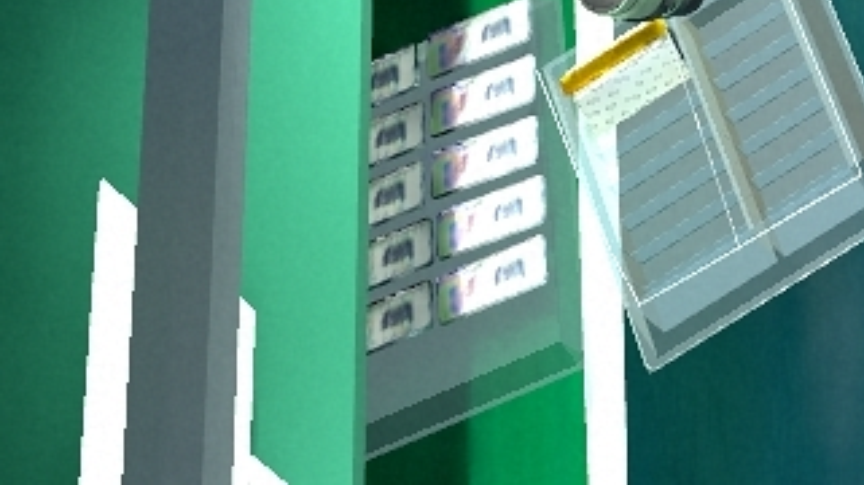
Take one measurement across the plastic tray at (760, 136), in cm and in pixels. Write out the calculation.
Actual size ~ 30.3 cm
Opposite edges: (586, 199), (863, 83)
Size in pixels = sqrt((863 - 586)**2 + (199 - 83)**2) = 300 px
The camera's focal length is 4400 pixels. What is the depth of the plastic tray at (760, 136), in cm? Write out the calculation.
Distance from the camera = focal length * actual size / size in pixels = 4400 * 30.3 / 300 = 444.4 cm
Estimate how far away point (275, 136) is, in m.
4.013
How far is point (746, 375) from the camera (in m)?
4.254
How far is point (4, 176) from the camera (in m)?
4.172
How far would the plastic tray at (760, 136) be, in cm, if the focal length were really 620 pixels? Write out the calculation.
Distance from the camera = focal length * actual size / size in pixels = 620 * 30.3 / 300 = 62.6 cm
